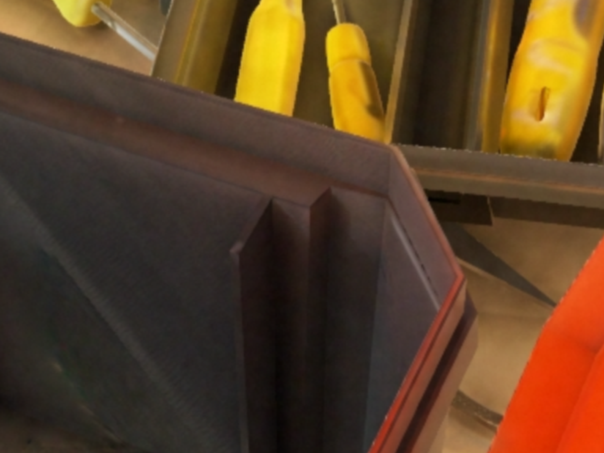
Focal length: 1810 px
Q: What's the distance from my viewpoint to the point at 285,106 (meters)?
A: I'd estimate 0.548 meters.
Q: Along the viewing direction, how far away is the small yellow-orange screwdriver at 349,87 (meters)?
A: The camera is 0.555 meters from the small yellow-orange screwdriver at 349,87.
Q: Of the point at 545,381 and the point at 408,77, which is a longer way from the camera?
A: It's the point at 408,77.
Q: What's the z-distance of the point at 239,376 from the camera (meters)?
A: The camera is 0.447 meters from the point at 239,376.
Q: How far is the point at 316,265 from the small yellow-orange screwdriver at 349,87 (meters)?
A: Close to 0.128 meters.
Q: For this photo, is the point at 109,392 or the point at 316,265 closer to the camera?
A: It looks like the point at 316,265 is nearer.
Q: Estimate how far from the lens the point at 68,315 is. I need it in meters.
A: About 0.493 meters from the camera.
